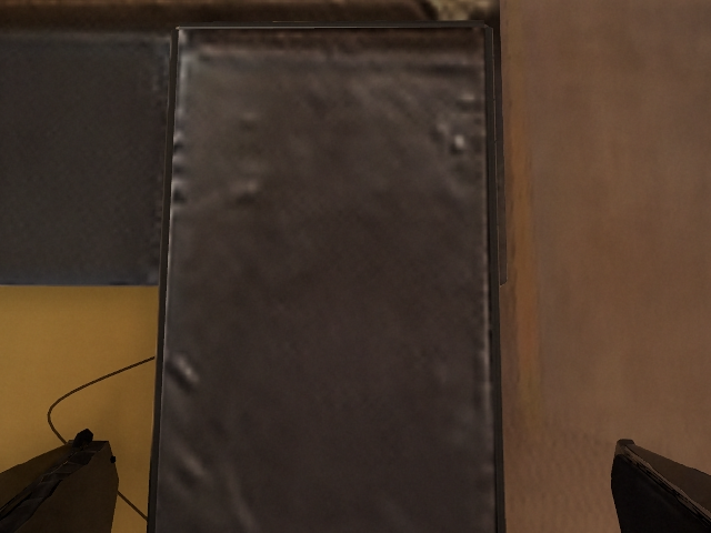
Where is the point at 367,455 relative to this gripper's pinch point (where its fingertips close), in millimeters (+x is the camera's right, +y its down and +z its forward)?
(1, -3, -11)

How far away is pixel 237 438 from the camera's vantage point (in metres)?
0.078

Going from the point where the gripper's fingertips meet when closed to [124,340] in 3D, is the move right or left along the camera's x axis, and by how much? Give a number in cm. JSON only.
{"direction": "left", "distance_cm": 2.9}

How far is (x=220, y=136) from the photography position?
0.083 metres

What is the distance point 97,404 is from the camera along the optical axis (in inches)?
3.60

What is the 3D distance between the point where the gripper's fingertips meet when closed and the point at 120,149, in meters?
0.047

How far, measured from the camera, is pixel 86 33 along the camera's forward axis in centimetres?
9.2

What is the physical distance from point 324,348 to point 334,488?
14 mm

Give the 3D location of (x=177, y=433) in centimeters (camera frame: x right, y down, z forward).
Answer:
(-1.9, 1.8, 7.8)

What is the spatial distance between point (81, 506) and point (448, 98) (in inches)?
2.30

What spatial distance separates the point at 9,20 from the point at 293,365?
0.057 meters

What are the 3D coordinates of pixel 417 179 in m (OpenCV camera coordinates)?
(0.007, -0.010, 0.082)

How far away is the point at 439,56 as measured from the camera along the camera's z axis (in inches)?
3.32

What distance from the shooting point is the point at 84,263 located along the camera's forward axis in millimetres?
88

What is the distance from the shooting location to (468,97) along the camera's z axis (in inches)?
3.28

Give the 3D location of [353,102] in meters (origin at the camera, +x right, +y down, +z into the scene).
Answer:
(0.000, -0.018, 0.084)

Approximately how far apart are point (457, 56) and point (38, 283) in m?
0.055

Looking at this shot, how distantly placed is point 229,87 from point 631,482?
2.45 inches

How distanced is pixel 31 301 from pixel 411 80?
2.12 inches

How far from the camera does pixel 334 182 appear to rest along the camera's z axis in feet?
0.269

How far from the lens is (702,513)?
0.216ft
